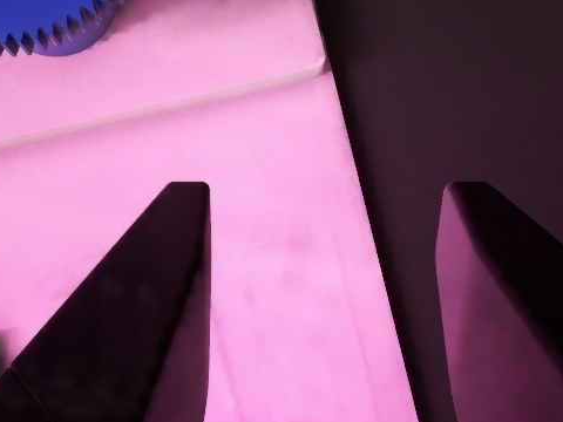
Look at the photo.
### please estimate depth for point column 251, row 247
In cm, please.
28.4 cm or so.

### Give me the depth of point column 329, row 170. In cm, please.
The camera is 28.7 cm from point column 329, row 170.

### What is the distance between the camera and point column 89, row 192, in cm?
Roughly 28.5 cm from the viewpoint.

